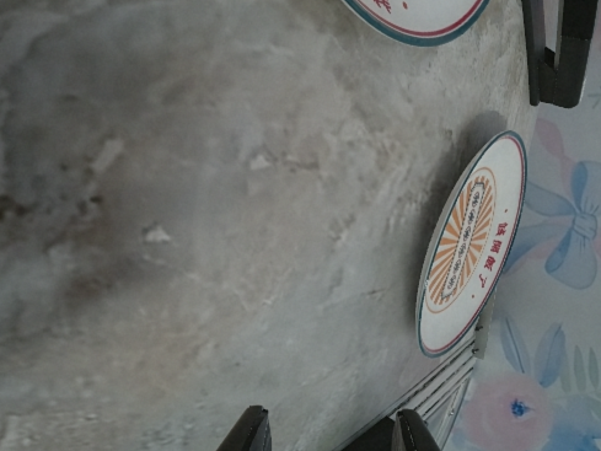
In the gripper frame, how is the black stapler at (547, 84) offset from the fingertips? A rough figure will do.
right 18 centimeters, then up 5 centimeters, then forward 29 centimeters
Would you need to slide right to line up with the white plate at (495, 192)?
yes
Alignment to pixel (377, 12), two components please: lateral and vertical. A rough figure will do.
right 1 centimeter, then up 9 centimeters
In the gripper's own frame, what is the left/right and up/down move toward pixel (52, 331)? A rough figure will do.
left 8 centimeters, then up 2 centimeters
